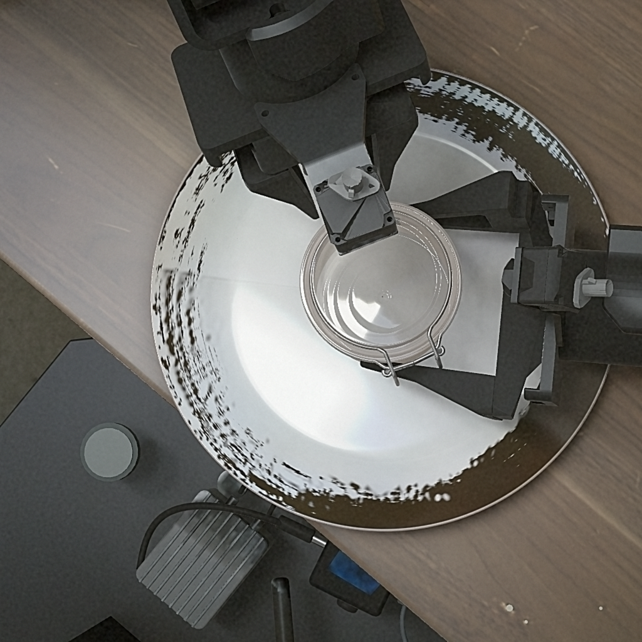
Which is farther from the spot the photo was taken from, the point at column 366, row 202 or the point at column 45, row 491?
the point at column 45, row 491
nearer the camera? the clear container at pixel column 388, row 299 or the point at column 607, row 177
the clear container at pixel column 388, row 299
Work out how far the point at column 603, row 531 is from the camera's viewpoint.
68.1 cm
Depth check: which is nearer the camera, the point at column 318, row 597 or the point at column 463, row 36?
the point at column 463, row 36
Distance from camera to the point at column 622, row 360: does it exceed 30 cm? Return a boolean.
true
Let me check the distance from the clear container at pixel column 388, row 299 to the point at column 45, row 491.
85.5 cm
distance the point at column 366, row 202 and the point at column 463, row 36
28.7 cm
